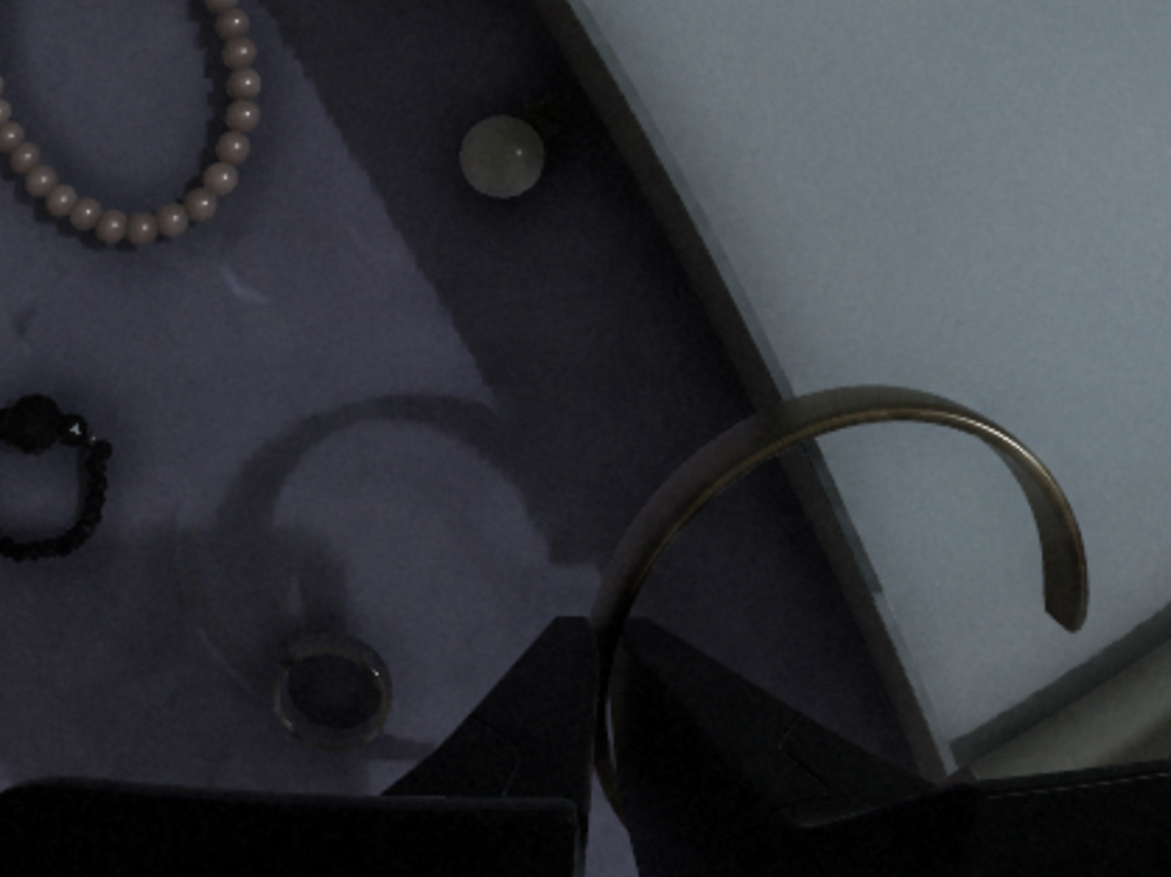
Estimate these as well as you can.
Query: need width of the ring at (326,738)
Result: 2.2 cm.
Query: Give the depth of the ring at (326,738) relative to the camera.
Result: 16.5 cm.
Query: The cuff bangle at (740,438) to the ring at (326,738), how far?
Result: 10.4 cm.
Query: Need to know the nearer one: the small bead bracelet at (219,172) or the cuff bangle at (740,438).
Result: The cuff bangle.
